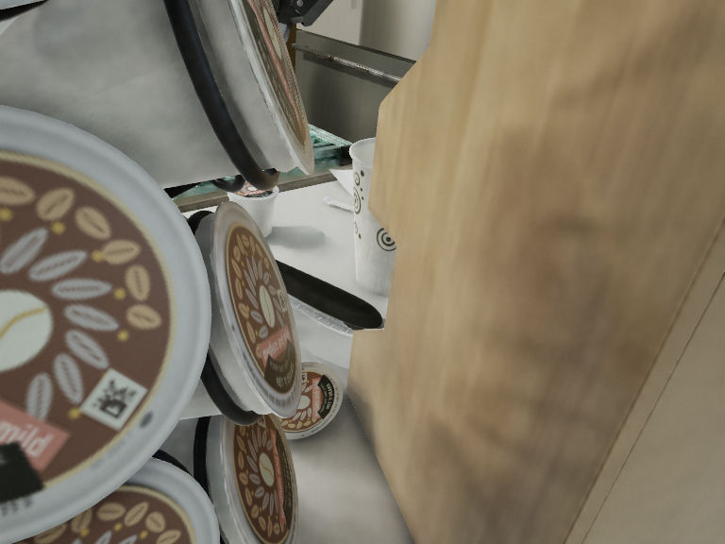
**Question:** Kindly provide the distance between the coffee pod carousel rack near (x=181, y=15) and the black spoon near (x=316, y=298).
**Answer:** Around 13.1 in.

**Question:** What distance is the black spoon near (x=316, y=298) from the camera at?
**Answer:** Around 15.6 in.

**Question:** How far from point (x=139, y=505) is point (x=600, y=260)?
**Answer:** Around 4.5 in.

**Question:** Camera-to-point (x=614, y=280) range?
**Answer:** Around 5.0 in.

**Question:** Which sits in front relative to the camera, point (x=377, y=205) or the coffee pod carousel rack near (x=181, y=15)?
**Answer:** The coffee pod carousel rack near (x=181, y=15).

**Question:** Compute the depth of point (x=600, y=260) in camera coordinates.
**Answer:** Around 5.1 in.

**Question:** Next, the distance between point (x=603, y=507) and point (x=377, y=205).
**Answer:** Around 6.5 in.

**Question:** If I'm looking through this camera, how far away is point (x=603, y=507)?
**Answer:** Around 5.9 in.

